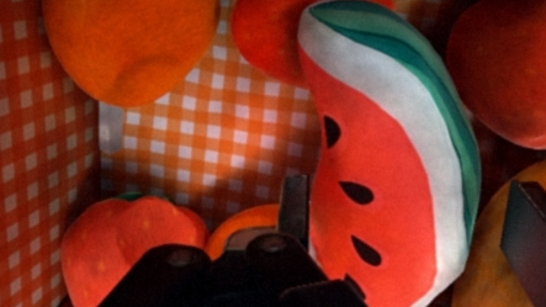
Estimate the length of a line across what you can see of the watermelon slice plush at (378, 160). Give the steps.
Actual size: about 5.0 cm
Edges: (317, 165), (479, 154)
Apparent size = sqrt((479 - 317)^2 + (165 - 154)^2) = 162 px
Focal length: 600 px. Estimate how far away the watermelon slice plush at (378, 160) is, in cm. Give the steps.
Depth = focal length * actual size / apparent size = 600 * 5.0 / 162 = 18.5 cm
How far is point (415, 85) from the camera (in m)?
0.154
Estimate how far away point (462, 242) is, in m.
0.178
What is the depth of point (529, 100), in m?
0.170
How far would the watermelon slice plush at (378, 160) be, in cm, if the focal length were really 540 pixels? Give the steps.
Depth = focal length * actual size / apparent size = 540 * 5.0 / 162 = 16.7 cm
